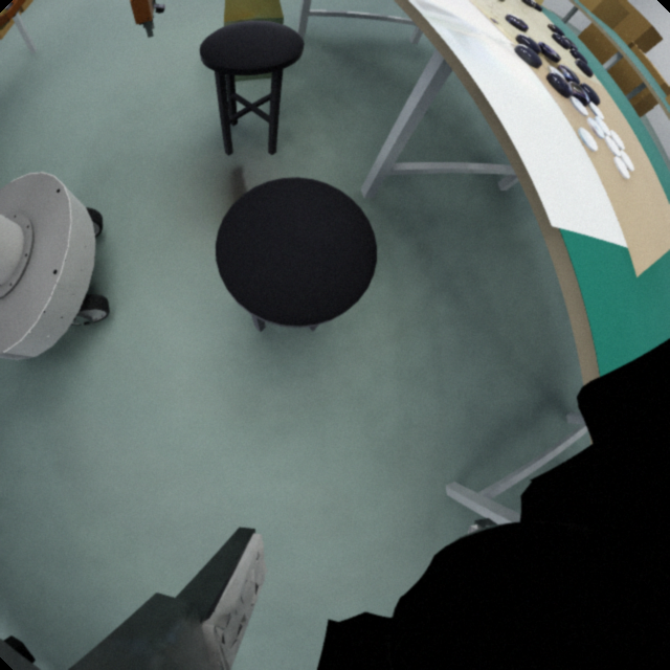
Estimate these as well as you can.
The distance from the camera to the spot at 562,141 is 34 cm.
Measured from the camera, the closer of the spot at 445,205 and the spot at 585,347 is the spot at 585,347.
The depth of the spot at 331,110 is 114 cm.
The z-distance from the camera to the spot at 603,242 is 33 cm.
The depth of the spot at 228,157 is 102 cm.
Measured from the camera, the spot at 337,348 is 101 cm away.
